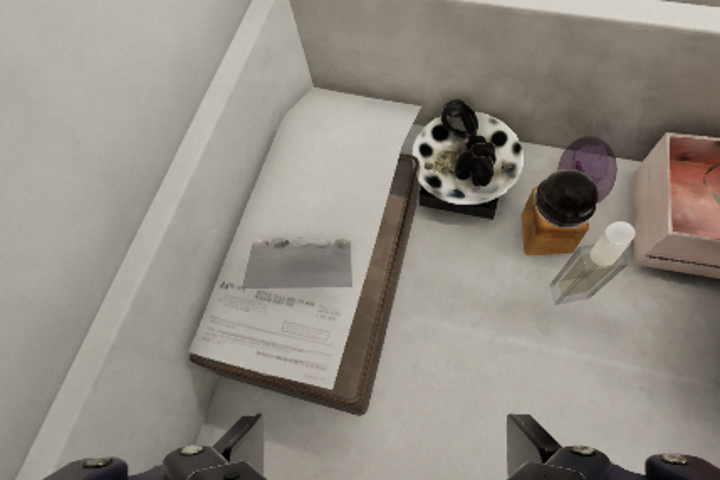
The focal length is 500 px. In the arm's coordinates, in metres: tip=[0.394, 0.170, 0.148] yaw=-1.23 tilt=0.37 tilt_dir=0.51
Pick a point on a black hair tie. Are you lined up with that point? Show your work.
Black hair tie: at (484, 158)
Spot straight below the gripper: (405, 453)
Offset right in the image ≈ 0.073 m
Offset up in the image ≈ 0.230 m
Image right, in the arm's axes = (cos(yaw), sin(yaw)) = (cos(-1.23), sin(-1.23)) = (0.334, -0.942)
Image up, in the arm's axes = (-sin(yaw), cos(yaw)) = (0.942, 0.334)
Move = offset right × image right + offset up × image up = 0.073 × (0.334, -0.942) + 0.230 × (0.942, 0.334) = (0.241, 0.008) m
New position = tip + move = (0.394, 0.170) + (0.241, 0.008) = (0.635, 0.178) m
Length of the move = √(0.241² + 0.008²) = 0.241 m
Lined up (within 0.02 m)? 0.241 ≥ 0.02, so no
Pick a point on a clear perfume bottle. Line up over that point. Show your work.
Clear perfume bottle: at (578, 281)
Spot straight below the gripper: (405, 453)
Offset right in the image ≈ 0.129 m
Offset up in the image ≈ 0.113 m
Image right, in the arm's axes = (cos(yaw), sin(yaw)) = (cos(-1.23), sin(-1.23)) = (0.334, -0.942)
Image up, in the arm's axes = (-sin(yaw), cos(yaw)) = (0.942, 0.334)
Move = offset right × image right + offset up × image up = 0.129 × (0.334, -0.942) + 0.113 × (0.942, 0.334) = (0.150, -0.084) m
New position = tip + move = (0.394, 0.170) + (0.150, -0.084) = (0.544, 0.086) m
Length of the move = √(0.150² + (-0.084)²) = 0.172 m
Already lined up (within 0.02 m)? 0.172 ≥ 0.02, so no
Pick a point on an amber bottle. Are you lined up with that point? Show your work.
Amber bottle: at (541, 230)
Spot straight below the gripper: (405, 453)
Offset right in the image ≈ 0.113 m
Offset up in the image ≈ 0.163 m
Image right, in the arm's axes = (cos(yaw), sin(yaw)) = (cos(-1.23), sin(-1.23)) = (0.334, -0.942)
Image up, in the arm's axes = (-sin(yaw), cos(yaw)) = (0.942, 0.334)
Move = offset right × image right + offset up × image up = 0.113 × (0.334, -0.942) + 0.163 × (0.942, 0.334) = (0.191, -0.052) m
New position = tip + move = (0.394, 0.170) + (0.191, -0.052) = (0.585, 0.118) m
Length of the move = √(0.191² + (-0.052)²) = 0.198 m
Lined up (within 0.02 m)? 0.198 ≥ 0.02, so no
